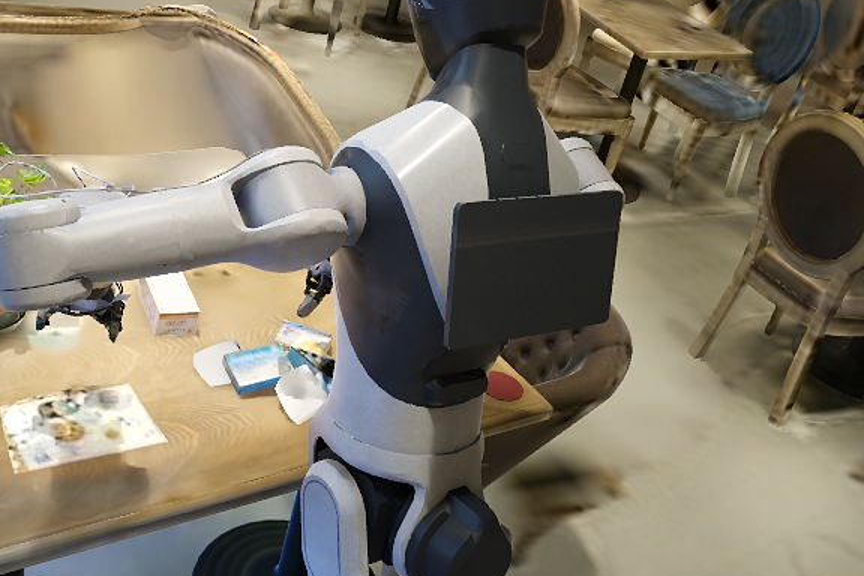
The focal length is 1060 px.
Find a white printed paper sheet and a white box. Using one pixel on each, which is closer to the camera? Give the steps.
White printed paper sheet: at (69, 426), depth: about 166.3 cm
White box: at (159, 291), depth: about 194.7 cm
Depths: 166.3 < 194.7
Closer: white printed paper sheet
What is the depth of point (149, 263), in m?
1.146
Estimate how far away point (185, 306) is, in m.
1.926
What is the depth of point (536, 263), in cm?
126.5
